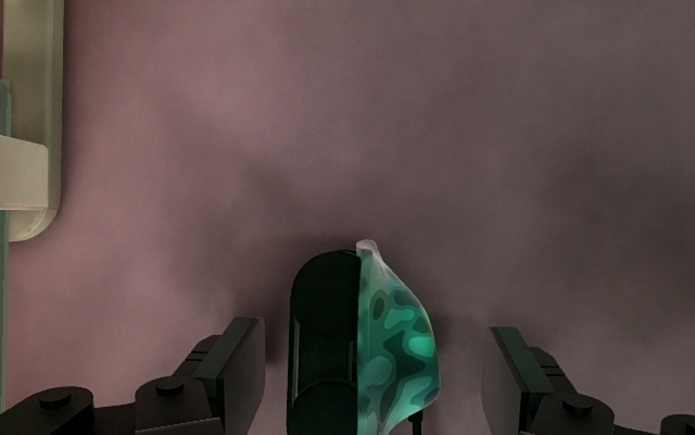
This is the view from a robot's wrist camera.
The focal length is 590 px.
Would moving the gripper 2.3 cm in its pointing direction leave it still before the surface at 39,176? No
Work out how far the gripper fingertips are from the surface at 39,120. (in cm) Around 10.9 cm to the surface at 39,120.
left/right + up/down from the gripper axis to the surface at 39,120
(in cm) It's 9.0 cm to the left and 5.9 cm up in the gripper's frame.
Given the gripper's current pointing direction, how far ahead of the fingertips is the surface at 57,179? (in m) I'd say 0.017 m.
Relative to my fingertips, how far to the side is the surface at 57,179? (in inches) That's 3.4 in to the left.
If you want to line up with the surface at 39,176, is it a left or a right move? Easy: left.
